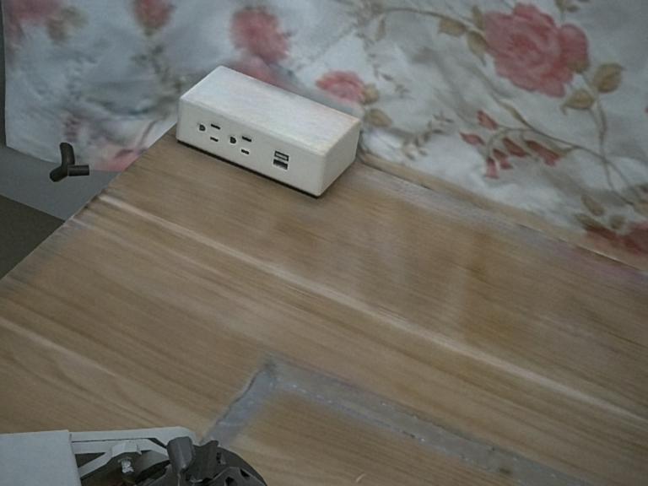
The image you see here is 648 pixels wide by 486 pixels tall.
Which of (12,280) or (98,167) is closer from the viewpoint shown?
(12,280)

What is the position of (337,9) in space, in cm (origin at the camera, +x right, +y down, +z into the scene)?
(1.1, -19.2, 126.7)

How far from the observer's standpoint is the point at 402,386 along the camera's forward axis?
1.12m

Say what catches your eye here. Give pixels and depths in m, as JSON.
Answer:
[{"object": "white power socket box", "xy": [235, 108], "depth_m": 1.297}]

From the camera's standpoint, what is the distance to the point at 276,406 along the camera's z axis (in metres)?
1.09

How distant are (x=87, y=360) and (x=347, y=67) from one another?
14.11 inches

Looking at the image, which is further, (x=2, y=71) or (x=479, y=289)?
(x=2, y=71)

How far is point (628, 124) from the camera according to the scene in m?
1.16

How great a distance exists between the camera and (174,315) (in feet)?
3.78

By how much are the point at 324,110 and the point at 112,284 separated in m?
0.26

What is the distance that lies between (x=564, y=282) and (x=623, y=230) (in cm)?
6.5

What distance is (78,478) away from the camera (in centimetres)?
58.0

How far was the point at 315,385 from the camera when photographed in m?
1.11

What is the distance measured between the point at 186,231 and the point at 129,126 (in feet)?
0.61

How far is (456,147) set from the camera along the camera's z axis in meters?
1.30

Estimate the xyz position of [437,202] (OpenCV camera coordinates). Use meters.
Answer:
(0.096, -0.035, 1.308)

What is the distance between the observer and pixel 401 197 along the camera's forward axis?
4.286ft

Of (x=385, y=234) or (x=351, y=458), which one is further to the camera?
(x=385, y=234)
